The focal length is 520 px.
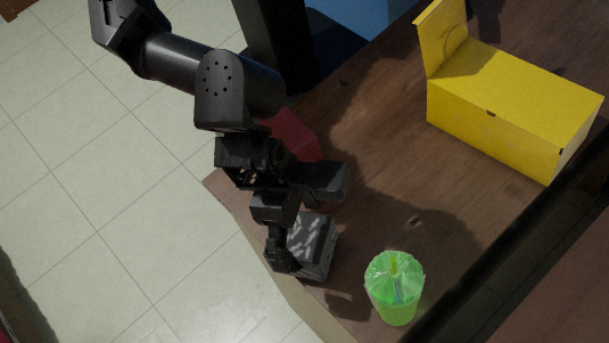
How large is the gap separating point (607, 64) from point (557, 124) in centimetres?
31.4

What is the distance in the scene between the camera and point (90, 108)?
237.6cm

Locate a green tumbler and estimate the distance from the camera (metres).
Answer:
[388,285], 0.735 metres

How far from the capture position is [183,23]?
2577 millimetres

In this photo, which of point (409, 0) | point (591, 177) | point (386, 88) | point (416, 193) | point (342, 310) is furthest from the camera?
point (409, 0)

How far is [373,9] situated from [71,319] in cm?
160.6

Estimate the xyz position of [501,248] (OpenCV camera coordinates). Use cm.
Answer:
(43.9, 17.2, 115.6)

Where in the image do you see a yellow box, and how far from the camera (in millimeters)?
(476, 99), 929 millimeters

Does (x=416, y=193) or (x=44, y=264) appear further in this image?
(x=44, y=264)

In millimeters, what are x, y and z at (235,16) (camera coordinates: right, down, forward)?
(-334, -745, 2537)

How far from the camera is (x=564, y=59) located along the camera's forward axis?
3.597ft

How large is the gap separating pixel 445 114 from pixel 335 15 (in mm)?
1447

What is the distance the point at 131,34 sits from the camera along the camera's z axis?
2.488ft

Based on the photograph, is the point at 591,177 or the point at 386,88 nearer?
the point at 386,88

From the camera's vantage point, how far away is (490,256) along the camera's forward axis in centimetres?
111.6

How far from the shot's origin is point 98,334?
1.785 metres

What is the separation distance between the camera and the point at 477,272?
1125 mm

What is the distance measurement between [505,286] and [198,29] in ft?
5.888

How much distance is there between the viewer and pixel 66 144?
2286 millimetres
